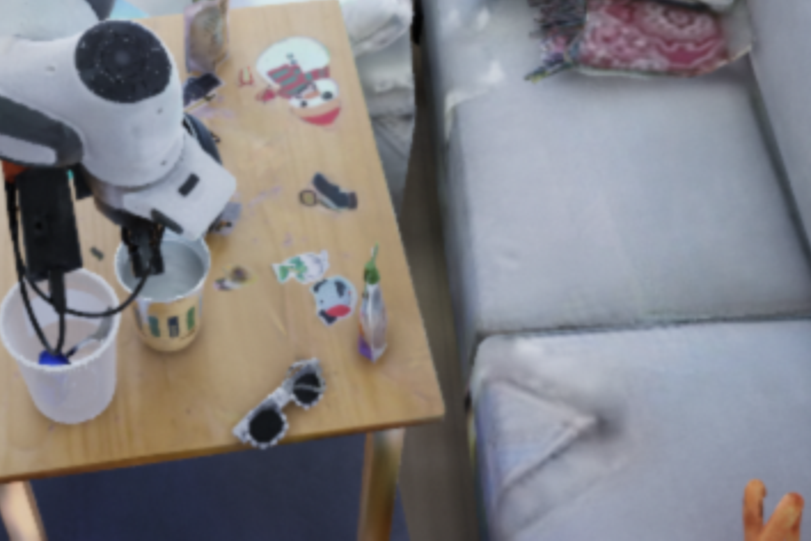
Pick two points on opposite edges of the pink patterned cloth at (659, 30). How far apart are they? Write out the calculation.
Actual size ≈ 38.4 cm
Edges: (529, 36), (753, 27)
Size in the image = √((753 - 529)² + (36 - 27)²) = 224 px
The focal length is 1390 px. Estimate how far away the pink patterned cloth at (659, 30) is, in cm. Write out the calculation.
Distance = focal length × actual size / size in the image = 1390 × 38.4 / 224 = 238.3 cm
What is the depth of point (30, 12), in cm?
106.1
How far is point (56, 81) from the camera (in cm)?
102.0
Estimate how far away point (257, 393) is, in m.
1.45
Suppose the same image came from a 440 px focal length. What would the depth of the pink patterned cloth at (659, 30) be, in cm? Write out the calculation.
Distance = focal length × actual size / size in the image = 440 × 38.4 / 224 = 75.4 cm
